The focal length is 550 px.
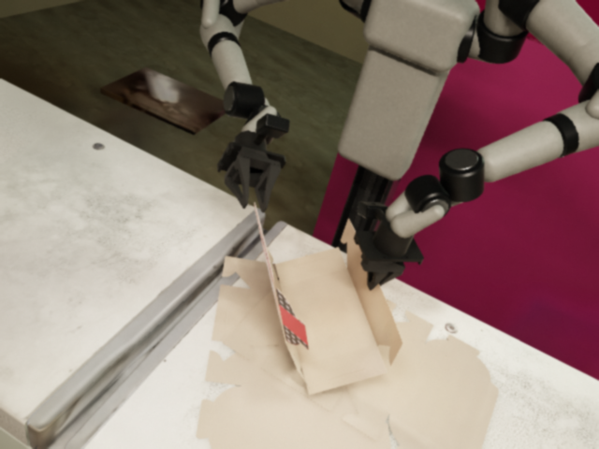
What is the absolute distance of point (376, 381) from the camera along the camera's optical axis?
3.023 feet

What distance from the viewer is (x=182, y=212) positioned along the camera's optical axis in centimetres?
115.1

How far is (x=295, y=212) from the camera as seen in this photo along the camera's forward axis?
8.711 ft

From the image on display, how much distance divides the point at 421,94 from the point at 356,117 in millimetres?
161

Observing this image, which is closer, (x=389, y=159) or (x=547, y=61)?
(x=389, y=159)

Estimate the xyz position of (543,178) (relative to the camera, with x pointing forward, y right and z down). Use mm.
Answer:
(1717, 765, -145)

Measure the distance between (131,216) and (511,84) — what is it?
1.167m

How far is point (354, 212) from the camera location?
1513mm

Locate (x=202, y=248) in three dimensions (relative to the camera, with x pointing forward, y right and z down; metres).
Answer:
(1.082, -0.191, 0.047)

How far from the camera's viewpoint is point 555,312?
1931 mm

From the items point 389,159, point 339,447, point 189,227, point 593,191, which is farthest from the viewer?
point 593,191

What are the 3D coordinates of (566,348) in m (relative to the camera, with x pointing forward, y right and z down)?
(1.982, 0.968, 0.449)

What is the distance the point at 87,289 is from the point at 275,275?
1.088 ft

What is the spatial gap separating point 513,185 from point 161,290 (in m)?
1.254

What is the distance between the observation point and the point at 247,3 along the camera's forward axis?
3.662 ft

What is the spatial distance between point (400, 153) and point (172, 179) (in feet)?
1.680

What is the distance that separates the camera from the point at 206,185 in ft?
4.074

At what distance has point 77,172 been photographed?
3.860 feet

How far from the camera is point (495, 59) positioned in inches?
40.79

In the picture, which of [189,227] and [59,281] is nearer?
[59,281]

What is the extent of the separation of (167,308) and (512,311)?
1.475m

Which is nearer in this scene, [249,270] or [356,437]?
[356,437]

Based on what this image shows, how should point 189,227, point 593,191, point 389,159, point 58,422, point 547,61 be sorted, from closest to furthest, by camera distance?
1. point 58,422
2. point 189,227
3. point 389,159
4. point 547,61
5. point 593,191
